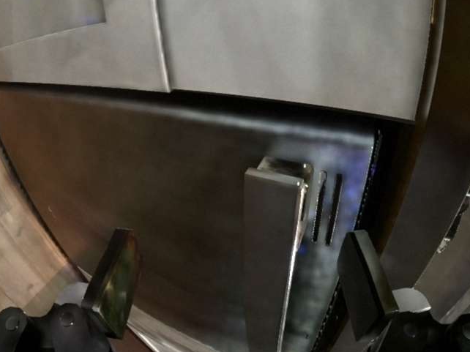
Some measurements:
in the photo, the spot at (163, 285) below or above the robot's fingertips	below
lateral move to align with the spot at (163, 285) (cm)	left: 14.3
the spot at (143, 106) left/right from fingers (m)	left: 0.085
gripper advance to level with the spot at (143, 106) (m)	0.130
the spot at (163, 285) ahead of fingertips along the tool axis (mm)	188
